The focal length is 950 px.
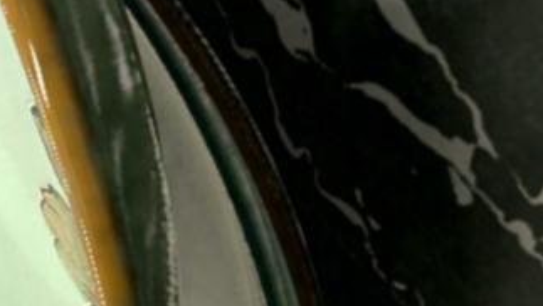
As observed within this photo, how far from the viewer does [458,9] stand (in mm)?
160

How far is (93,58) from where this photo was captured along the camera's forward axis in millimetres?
96

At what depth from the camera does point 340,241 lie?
0.206 metres

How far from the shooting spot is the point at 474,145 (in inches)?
6.61

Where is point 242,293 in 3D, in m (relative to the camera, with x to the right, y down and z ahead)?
(-0.006, 0.030, 0.205)

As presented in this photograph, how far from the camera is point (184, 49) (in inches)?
6.89

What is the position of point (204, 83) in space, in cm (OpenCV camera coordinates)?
(-1.2, -1.3, 17.4)

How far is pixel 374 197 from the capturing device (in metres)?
0.193

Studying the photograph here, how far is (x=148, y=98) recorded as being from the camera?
139mm

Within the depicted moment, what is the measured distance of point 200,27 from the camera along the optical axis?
0.215m

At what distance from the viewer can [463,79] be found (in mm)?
165
